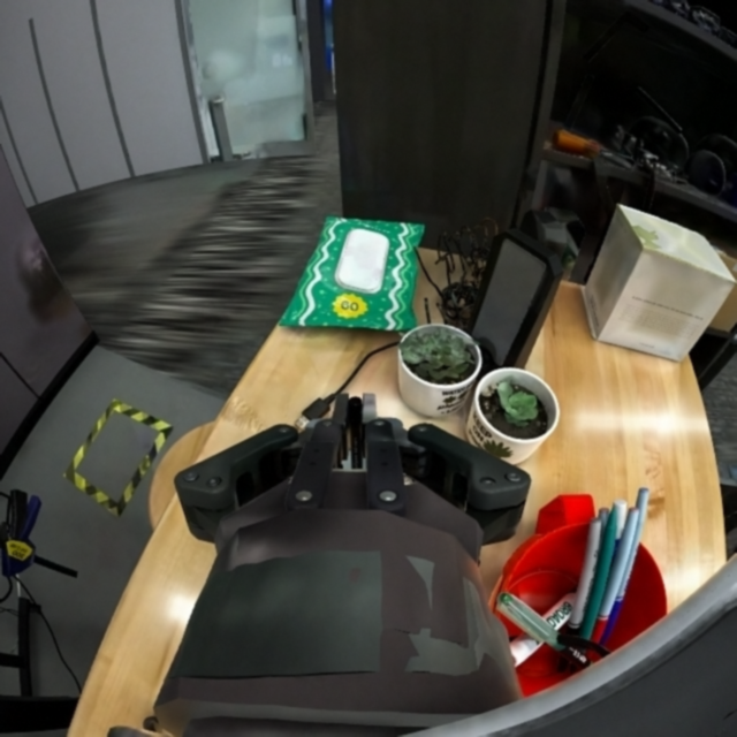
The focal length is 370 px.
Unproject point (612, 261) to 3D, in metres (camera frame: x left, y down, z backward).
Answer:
(-0.320, -0.140, -0.400)

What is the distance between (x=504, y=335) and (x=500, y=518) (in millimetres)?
245

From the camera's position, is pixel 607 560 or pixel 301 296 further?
pixel 301 296

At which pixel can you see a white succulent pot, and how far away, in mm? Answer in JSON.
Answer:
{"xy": [533, 411], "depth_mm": 308}

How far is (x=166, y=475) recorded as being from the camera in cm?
65.5

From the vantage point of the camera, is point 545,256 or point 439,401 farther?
point 439,401

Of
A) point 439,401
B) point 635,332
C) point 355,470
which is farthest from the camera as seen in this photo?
point 635,332

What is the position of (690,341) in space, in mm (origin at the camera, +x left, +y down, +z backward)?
(-444, -37, -375)

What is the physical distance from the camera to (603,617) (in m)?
0.19

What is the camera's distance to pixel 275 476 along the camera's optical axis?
159 mm

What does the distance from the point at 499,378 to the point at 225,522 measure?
0.29 metres

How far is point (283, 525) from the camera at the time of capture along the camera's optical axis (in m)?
0.07

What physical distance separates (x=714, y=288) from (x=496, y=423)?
13.53 inches

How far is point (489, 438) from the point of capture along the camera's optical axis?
30.3 cm

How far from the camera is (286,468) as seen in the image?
0.504ft

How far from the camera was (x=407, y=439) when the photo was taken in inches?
6.16

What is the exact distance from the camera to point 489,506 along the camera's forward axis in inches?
4.45

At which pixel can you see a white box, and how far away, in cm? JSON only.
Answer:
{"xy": [630, 281], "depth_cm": 35.2}

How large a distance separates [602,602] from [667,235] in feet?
1.38
